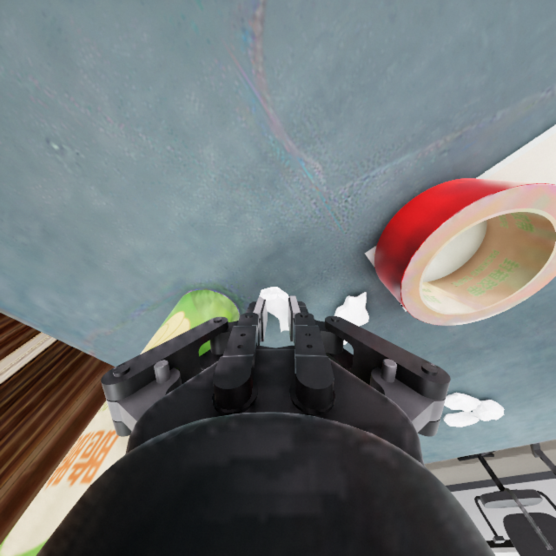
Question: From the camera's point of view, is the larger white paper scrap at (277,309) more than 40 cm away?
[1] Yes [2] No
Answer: [2] No

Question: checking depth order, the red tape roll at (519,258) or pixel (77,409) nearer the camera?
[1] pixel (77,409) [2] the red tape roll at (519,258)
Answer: [2] the red tape roll at (519,258)

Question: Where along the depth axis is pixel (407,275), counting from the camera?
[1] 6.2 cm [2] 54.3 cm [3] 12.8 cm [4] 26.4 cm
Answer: [3] 12.8 cm

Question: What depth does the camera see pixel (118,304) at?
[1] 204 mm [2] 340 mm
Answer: [1] 204 mm

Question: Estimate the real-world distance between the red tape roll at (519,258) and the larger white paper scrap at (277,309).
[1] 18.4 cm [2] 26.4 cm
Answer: [1] 18.4 cm

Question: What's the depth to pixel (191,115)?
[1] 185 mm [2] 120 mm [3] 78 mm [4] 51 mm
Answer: [2] 120 mm

